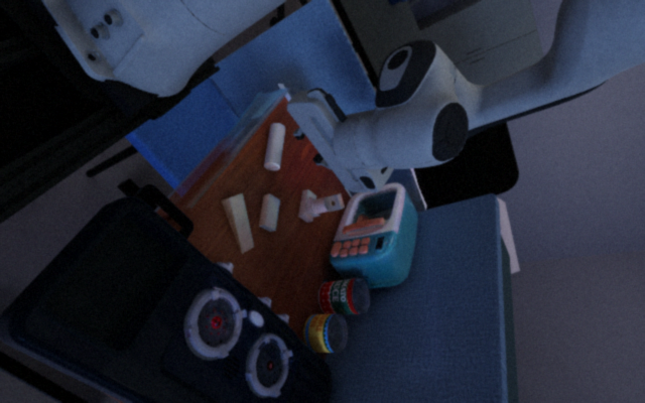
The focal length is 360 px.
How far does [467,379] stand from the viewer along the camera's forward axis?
53.2 centimetres

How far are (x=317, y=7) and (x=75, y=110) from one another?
551 millimetres

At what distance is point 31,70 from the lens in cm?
42.4

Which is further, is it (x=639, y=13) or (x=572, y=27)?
(x=572, y=27)

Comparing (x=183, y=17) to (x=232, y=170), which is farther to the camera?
(x=232, y=170)

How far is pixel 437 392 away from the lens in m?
0.539

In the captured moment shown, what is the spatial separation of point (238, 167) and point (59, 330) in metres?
0.346

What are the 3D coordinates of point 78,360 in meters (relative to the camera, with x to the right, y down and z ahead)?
(-0.228, 0.148, 0.336)

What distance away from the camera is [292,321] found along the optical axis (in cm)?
64.0

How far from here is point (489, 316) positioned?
23.07 inches

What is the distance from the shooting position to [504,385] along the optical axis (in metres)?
0.511

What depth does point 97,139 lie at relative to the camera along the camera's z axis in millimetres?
429

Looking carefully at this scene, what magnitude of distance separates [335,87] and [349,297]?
1.687ft

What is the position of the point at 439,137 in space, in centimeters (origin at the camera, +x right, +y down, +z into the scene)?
(13.9, -7.6, 42.7)

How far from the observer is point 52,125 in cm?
43.0

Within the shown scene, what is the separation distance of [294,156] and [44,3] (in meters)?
0.452

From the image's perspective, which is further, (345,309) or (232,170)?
(345,309)

